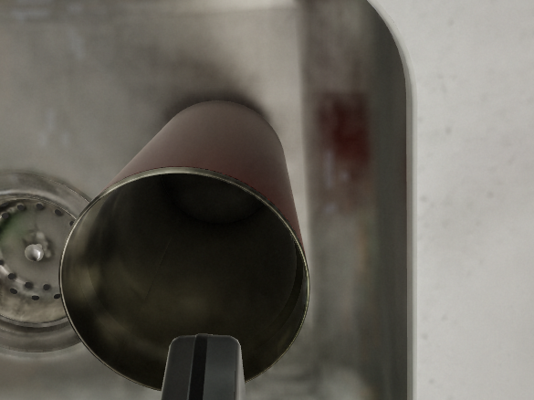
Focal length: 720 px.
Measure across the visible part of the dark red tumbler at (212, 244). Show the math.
True size ≈ 8.7 cm
Opposite edges: (58, 277), (299, 226)
Apparent size = √((299 - 58)² + (277 - 226)²) = 246 px
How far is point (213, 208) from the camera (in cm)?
38.0
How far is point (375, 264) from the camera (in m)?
0.38
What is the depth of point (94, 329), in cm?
26.6
